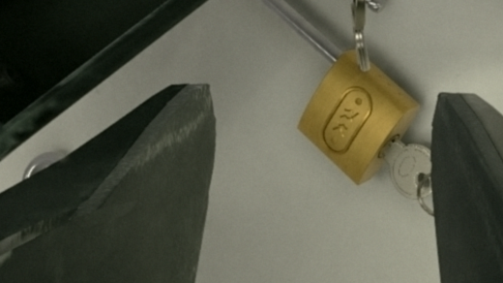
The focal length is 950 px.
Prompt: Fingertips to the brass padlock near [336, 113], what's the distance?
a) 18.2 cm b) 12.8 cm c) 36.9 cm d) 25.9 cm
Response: b

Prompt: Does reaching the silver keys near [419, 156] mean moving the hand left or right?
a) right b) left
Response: a

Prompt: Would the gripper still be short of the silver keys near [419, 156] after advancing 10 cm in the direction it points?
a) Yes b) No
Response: b

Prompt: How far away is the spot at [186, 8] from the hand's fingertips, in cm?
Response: 2.5 cm.

